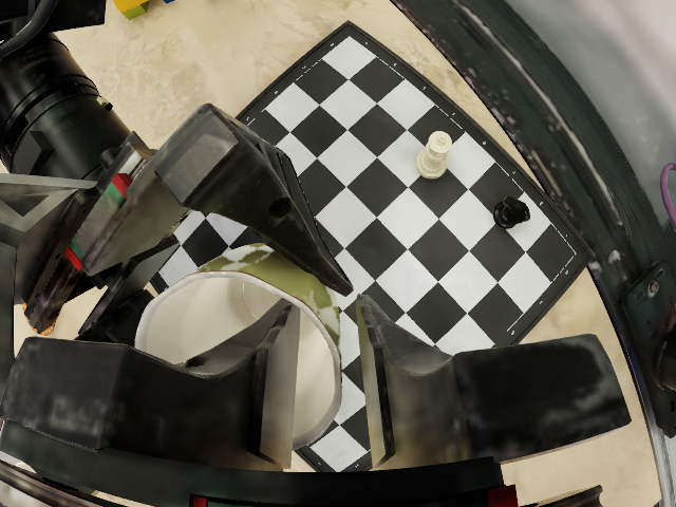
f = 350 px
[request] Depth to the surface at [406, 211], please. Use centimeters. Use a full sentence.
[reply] Along the camera's viewing axis, the surface at [406, 211] is 27.5 centimeters out.
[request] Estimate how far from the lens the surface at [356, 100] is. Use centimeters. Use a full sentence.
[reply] The camera sees the surface at [356, 100] at a depth of 28.4 centimeters.
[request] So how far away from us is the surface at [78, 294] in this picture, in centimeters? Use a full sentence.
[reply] Looking through the camera, the surface at [78, 294] is about 12.2 centimeters away.
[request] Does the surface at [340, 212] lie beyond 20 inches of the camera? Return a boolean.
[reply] false
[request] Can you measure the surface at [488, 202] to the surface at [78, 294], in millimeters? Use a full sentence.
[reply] The actual distance between the surface at [488, 202] and the surface at [78, 294] is close to 282 millimeters.
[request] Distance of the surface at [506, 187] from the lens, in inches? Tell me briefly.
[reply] The surface at [506, 187] sits 10.4 inches from the camera.
